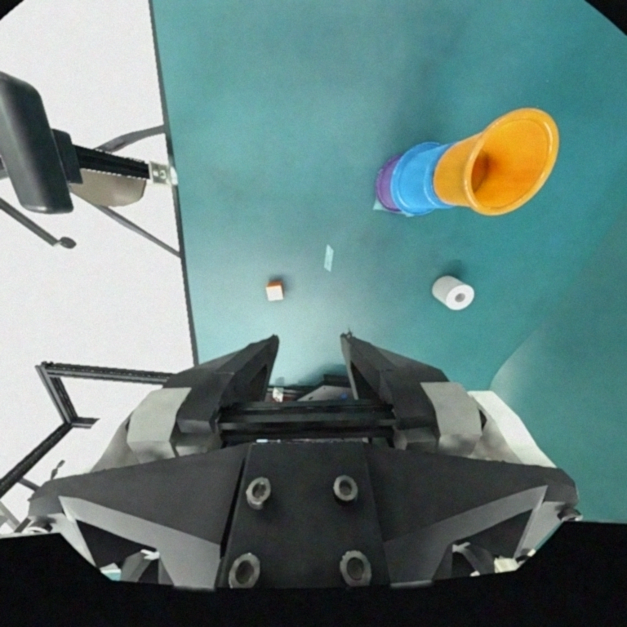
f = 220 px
From the viewpoint of this photo, the orange cup at pixel (469,175) is 153 mm away.
The 3D distance between pixel (0,113) and the orange cup at pixel (469,175) comes to 334 mm.
The distance between the lens and pixel (221,86) is 283 mm.
Of pixel (438,360) and pixel (221,25), the lower depth value goes to pixel (221,25).
The depth at pixel (0,113) is 160 mm.
Seen from the camera, pixel (527,52) lies at a depth of 274 mm.
Measured from the camera, pixel (544,473) is 62 mm away.
The distance between the lens and pixel (304,349) is 468 mm.
